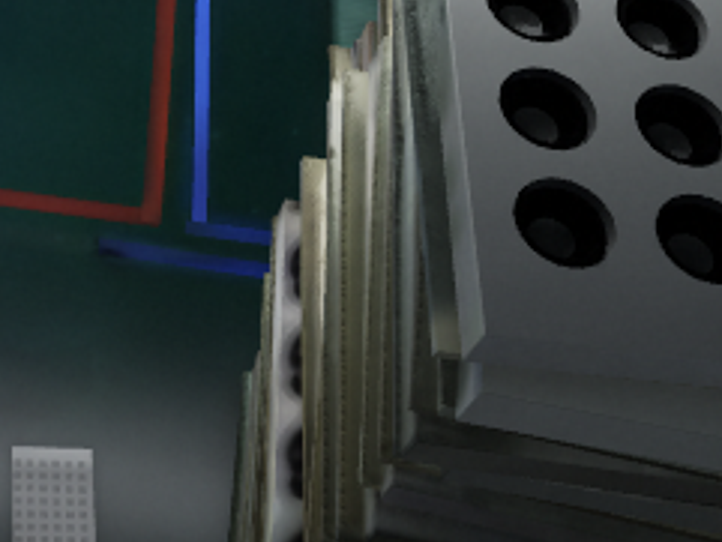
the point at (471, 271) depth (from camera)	0.67 metres.
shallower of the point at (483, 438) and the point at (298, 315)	The point at (483, 438).
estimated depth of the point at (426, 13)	0.77 metres.
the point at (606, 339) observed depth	0.67 metres.
